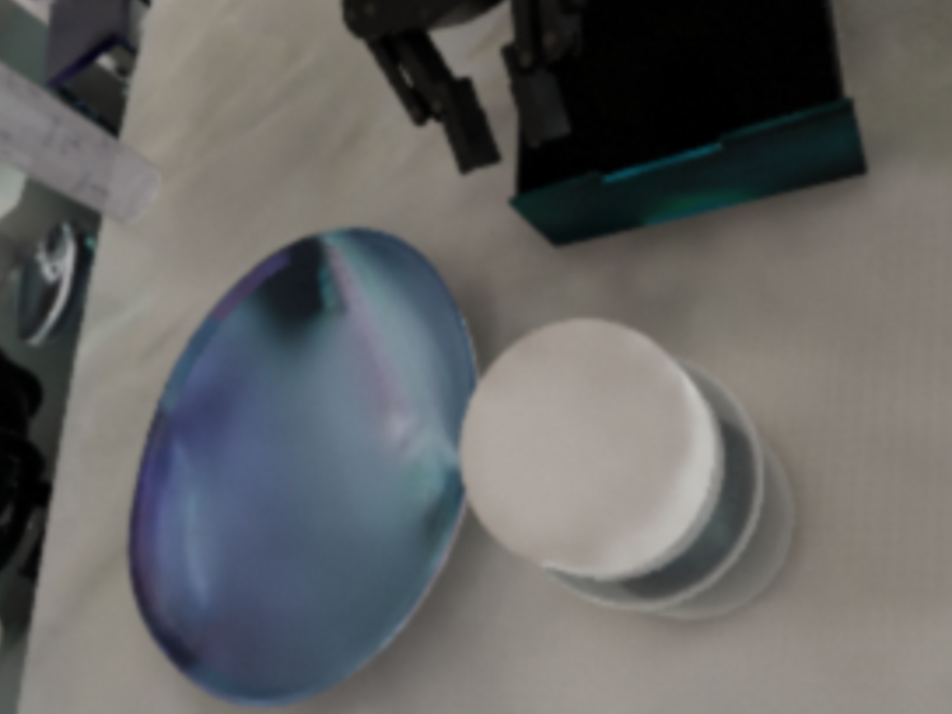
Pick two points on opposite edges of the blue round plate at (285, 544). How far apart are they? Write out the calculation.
True size ≈ 24.9 cm
Opposite edges: (229, 702), (385, 234)
Size in pixels = sqrt((385 - 229)^2 + (702 - 234)^2) = 493 px
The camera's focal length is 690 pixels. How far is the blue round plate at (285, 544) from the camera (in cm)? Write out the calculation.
Distance from the camera = focal length * true size / size in pixels = 690 * 24.9 / 493 = 34.8 cm
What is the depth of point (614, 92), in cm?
34.1
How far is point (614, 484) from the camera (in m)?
0.17
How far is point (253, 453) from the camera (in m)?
0.41
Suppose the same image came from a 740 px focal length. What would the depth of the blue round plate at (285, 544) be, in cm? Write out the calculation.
Distance from the camera = focal length * true size / size in pixels = 740 * 24.9 / 493 = 37.4 cm
